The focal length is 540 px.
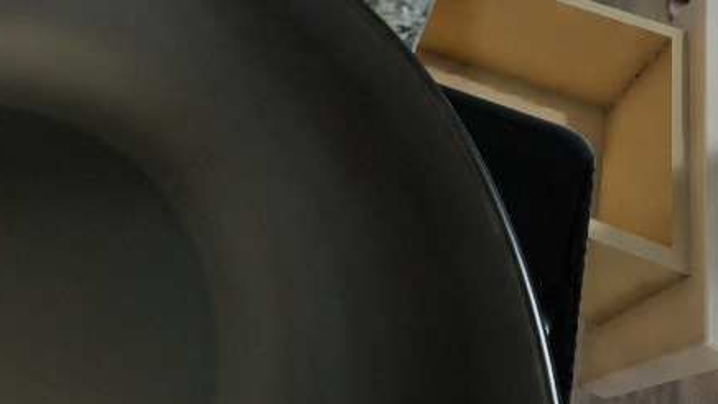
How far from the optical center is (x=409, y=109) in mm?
92

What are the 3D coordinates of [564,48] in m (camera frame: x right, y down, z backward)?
(0.144, -0.109, -0.380)

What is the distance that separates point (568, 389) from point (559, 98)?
0.333 metres

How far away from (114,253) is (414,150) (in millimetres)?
63

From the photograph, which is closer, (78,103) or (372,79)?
(372,79)

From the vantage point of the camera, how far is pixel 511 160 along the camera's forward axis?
0.481 feet

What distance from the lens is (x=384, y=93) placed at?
96 mm

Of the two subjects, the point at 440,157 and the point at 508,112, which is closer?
the point at 440,157

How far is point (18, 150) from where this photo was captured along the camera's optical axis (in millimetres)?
112

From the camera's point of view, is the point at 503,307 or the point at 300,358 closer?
the point at 503,307

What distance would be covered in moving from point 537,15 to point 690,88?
102 mm

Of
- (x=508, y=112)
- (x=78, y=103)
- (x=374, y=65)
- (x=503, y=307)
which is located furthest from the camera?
(x=508, y=112)

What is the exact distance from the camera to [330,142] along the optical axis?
10.5 centimetres

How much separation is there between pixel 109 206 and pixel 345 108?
5.4 centimetres

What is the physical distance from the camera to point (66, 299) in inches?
3.95

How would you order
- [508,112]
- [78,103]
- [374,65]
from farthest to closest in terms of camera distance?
[508,112], [78,103], [374,65]

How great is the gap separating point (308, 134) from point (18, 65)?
74 millimetres

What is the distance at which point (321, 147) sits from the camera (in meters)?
0.106

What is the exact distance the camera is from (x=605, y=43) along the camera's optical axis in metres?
0.367

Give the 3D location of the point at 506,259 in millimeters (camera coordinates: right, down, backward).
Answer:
(20, 8, -77)

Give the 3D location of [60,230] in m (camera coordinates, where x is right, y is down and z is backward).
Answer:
(-0.061, 0.006, -0.106)

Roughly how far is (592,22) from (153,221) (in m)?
0.339

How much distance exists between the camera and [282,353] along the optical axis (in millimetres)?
100
